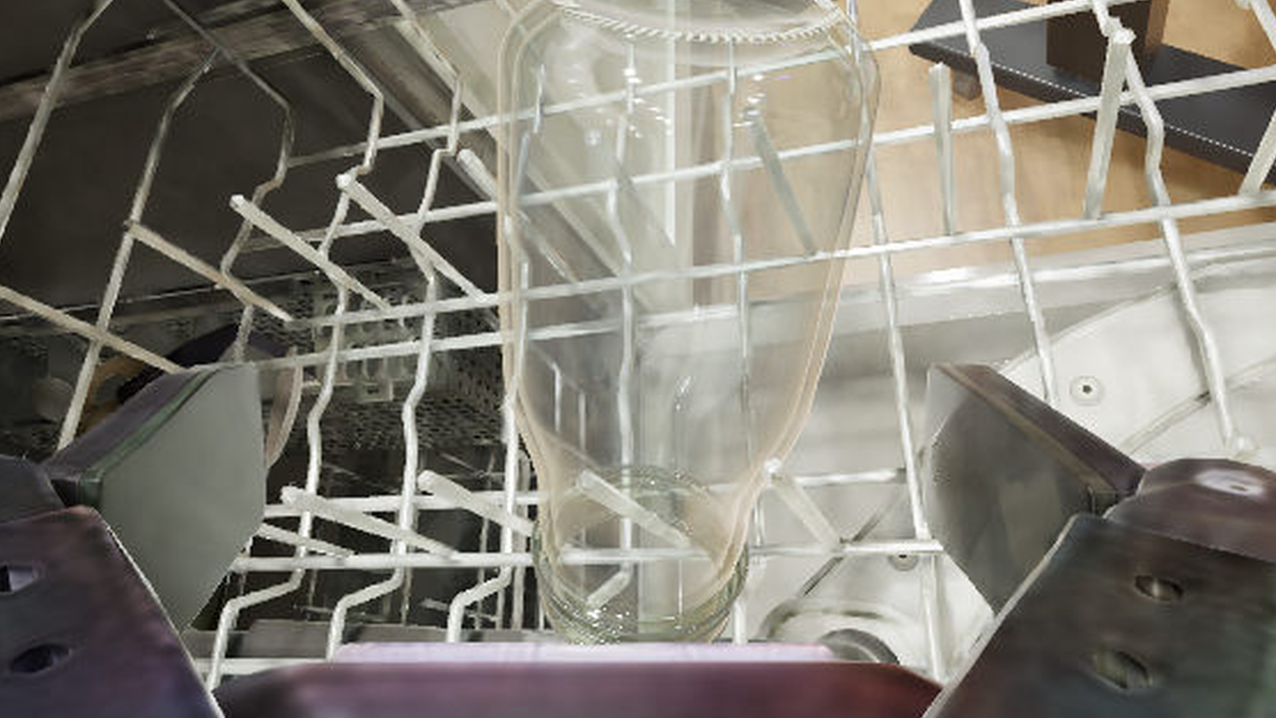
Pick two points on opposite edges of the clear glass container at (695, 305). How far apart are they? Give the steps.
Actual span ≈ 7.0 cm
Edge pixels: (500, 305), (837, 305)
Span in the image = 837 - 500 = 337 px
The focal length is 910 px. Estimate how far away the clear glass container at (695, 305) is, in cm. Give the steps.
Depth = focal length * actual span / span in the image = 910 * 7.0 / 337 = 18.9 cm
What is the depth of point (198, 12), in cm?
42.4
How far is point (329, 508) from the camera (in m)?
0.243
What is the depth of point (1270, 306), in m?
0.268
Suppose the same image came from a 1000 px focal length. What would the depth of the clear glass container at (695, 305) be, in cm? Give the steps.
Depth = focal length * actual span / span in the image = 1000 * 7.0 / 337 = 20.8 cm
